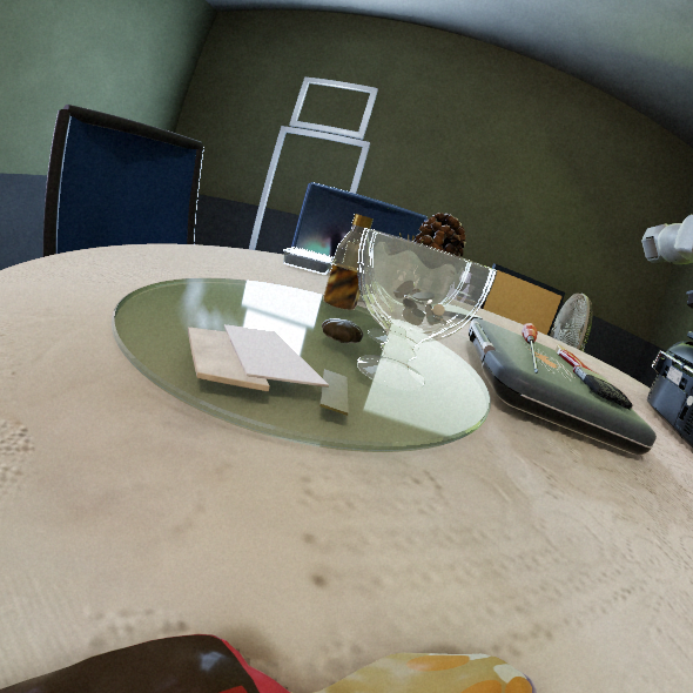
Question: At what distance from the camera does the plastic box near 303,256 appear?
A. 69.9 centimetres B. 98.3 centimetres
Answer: A. 69.9 centimetres

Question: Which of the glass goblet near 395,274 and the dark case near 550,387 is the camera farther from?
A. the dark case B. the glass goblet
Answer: A. the dark case

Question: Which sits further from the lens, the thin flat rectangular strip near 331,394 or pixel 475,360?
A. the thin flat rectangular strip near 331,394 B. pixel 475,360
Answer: B. pixel 475,360

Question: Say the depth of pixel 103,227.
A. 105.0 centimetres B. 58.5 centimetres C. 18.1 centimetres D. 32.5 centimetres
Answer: B. 58.5 centimetres

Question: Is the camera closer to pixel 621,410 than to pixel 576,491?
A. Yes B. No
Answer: B. No

